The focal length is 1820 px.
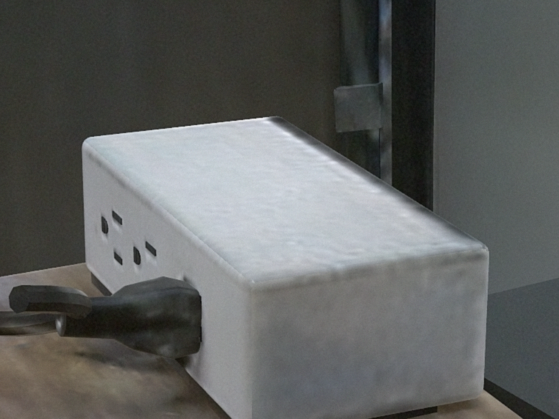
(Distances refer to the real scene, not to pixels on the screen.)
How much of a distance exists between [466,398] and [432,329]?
2.5 centimetres

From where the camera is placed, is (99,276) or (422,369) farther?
(99,276)

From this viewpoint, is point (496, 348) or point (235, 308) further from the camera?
point (496, 348)

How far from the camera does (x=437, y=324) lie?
47.8 centimetres

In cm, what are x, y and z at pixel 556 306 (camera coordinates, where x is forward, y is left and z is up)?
(64.2, -9.8, -3.4)

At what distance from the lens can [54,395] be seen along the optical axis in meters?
0.51

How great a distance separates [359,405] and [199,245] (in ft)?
0.20

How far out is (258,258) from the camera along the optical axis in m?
0.47

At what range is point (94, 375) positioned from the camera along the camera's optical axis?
1.696ft

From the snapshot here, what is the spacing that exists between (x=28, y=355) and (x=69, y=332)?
0.06 meters

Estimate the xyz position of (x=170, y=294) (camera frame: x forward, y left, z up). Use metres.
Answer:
(0.481, 0.029, -0.022)

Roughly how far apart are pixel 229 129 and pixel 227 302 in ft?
0.40

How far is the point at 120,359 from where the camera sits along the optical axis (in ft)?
1.73

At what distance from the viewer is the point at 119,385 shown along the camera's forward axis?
1.675 feet

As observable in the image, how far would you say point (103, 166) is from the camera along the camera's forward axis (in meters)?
0.55

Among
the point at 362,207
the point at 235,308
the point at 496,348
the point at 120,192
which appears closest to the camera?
the point at 235,308

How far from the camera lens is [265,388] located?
1.516ft
